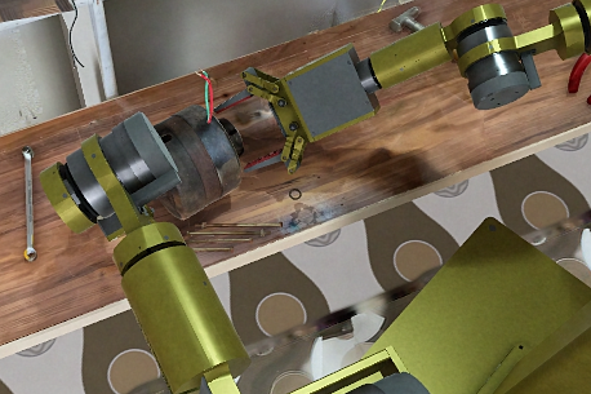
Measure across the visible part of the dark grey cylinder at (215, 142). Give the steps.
Physical size ~ 12.2 cm
Endpoints: (194, 104), (239, 185)
Size in the image = sqrt((239 - 194)**2 + (185 - 104)**2) = 93 px
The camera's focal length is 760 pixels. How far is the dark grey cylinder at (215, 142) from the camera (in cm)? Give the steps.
Depth = focal length * physical size / size in the image = 760 * 12.2 / 93 = 99.7 cm
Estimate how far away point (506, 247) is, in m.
1.252
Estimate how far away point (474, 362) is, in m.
1.168
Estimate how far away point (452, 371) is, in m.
1.161
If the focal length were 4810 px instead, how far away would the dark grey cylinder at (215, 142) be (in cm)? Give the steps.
Depth = focal length * physical size / size in the image = 4810 * 12.2 / 93 = 631.0 cm
